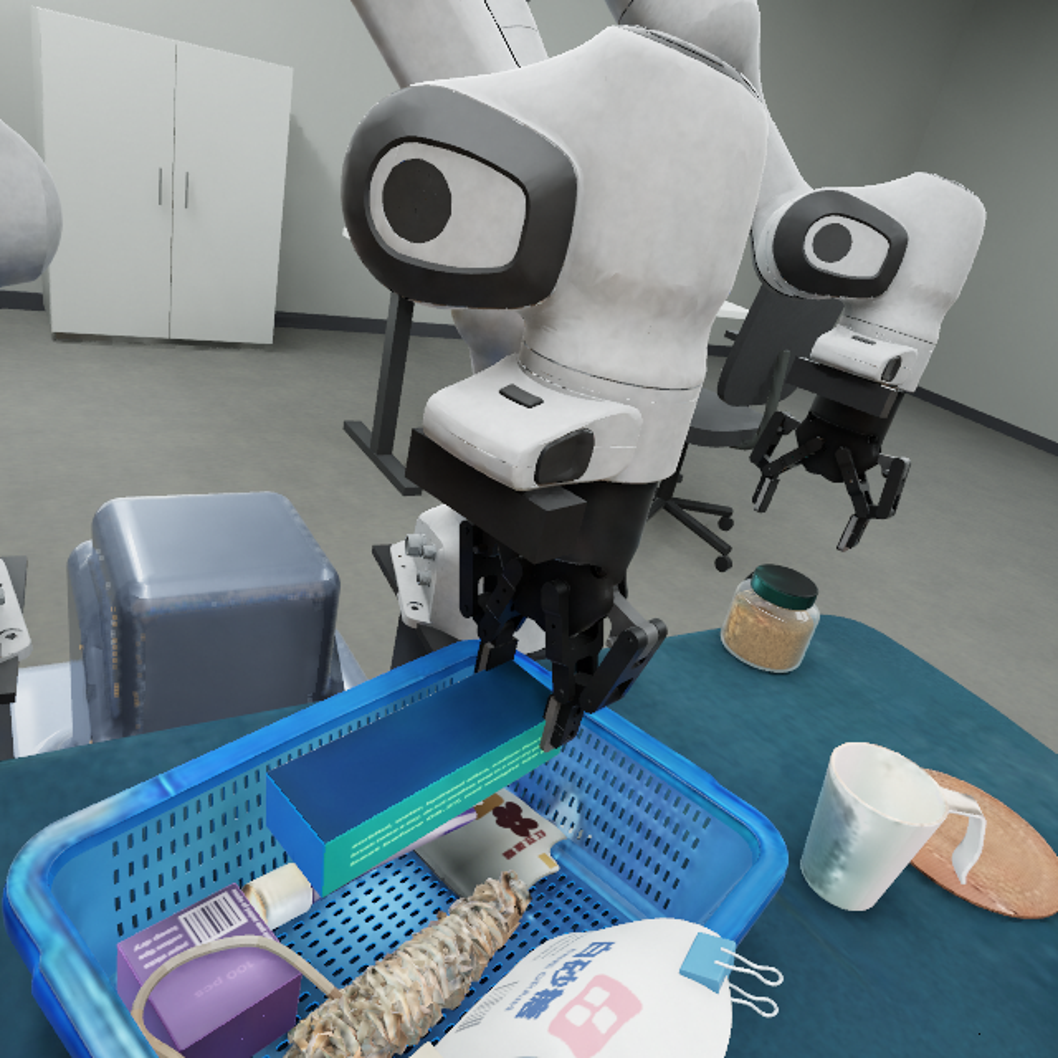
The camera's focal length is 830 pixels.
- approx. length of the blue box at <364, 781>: 16.2 cm.
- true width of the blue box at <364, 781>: 6.3 cm.
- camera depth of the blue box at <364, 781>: 39.9 cm.
